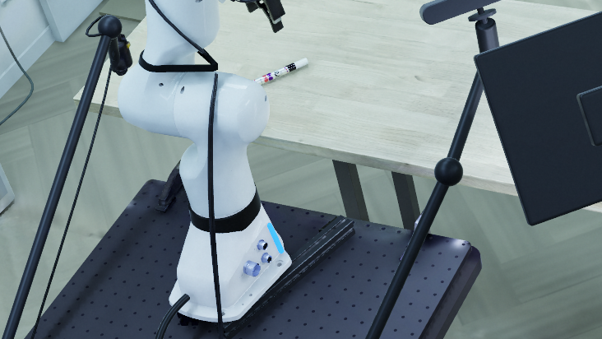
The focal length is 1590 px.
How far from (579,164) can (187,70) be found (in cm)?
60.3

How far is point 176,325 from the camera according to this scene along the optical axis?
2.656 m

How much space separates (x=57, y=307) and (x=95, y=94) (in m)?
0.699

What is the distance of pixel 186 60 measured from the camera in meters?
2.466

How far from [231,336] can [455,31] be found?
931mm

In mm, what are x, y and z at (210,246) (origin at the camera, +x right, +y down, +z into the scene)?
(-147, 125, 2584)

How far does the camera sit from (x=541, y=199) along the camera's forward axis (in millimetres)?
2327

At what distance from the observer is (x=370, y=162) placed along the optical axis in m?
3.003

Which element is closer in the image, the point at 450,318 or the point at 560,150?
the point at 560,150

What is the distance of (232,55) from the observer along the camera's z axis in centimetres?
332.6

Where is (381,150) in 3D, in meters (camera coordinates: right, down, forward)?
(0.151, -0.036, 2.997)

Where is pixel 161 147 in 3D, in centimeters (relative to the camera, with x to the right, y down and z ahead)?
(-37.4, -5.8, 427.6)

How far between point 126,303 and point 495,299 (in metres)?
1.148

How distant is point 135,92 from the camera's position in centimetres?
246.8

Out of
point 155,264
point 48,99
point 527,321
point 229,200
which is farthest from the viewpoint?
point 48,99

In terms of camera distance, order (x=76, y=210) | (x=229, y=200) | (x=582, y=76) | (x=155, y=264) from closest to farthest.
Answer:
(x=582, y=76), (x=229, y=200), (x=155, y=264), (x=76, y=210)

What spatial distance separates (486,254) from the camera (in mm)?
3713

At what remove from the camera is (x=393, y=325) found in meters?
2.553

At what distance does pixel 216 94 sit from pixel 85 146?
6.558 ft

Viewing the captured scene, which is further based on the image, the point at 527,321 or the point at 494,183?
the point at 527,321

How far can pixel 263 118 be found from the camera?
2427mm

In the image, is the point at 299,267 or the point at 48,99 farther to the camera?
the point at 48,99

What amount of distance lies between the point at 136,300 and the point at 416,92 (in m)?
0.734
